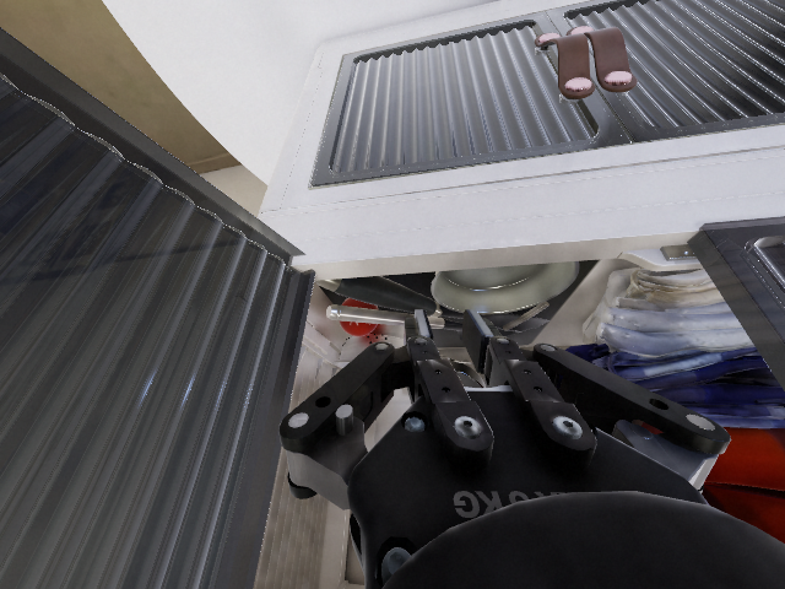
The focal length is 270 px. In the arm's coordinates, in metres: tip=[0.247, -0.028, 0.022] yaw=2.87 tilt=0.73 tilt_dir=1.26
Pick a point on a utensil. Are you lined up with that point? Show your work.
Utensil: pixel (347, 314)
Spot straight below the gripper: (438, 265)
Gap right in the picture ≈ -0.064 m
Gap up in the picture ≈ -0.010 m
Picture right, in the arm's axes = (cos(yaw), sin(yaw)) = (cos(2.87), sin(2.87)) = (-0.963, 0.268)
Picture up, in the arm's axes = (-sin(yaw), cos(yaw)) = (-0.268, -0.963)
Move = gap right × picture right + gap up × picture up = -0.064 × (-0.963, 0.268) + (-0.010) × (-0.268, -0.963) = (0.064, -0.008) m
Goal = tip + move = (0.247, -0.028) + (0.064, -0.008) = (0.311, -0.036) m
Distance to move = √(0.064² + (-0.008)²) = 0.064 m
Lined up (within 0.02 m)? 0.064 ≥ 0.02, so no
